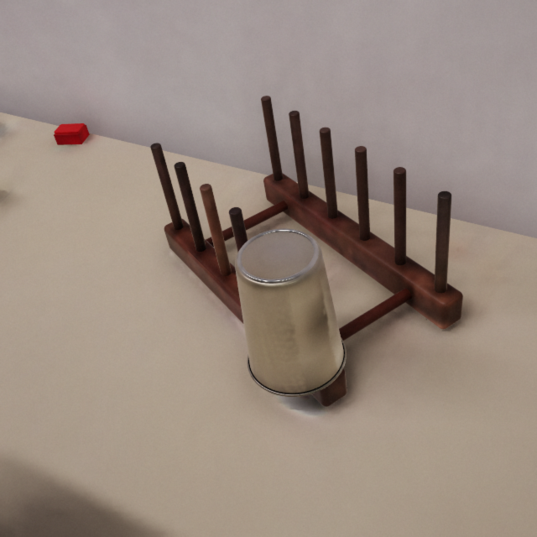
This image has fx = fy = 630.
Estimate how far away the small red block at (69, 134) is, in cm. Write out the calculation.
True span ≈ 3.8 cm
Opposite edges: (53, 135), (88, 133)
Apparent span = √((88 - 53)² + (135 - 133)²) = 35 px
Distance = focal length · true span / apparent span = 630 · 3.8 / 35 = 68.4 cm
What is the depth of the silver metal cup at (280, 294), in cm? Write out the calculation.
True span ≈ 9.8 cm
Opposite edges: (265, 231), (305, 395)
Apparent span = √((305 - 265)² + (395 - 231)²) = 169 px
Distance = focal length · true span / apparent span = 630 · 9.8 / 169 = 36.5 cm
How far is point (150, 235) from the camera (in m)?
0.553
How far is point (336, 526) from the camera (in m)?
0.331
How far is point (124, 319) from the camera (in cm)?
47.5
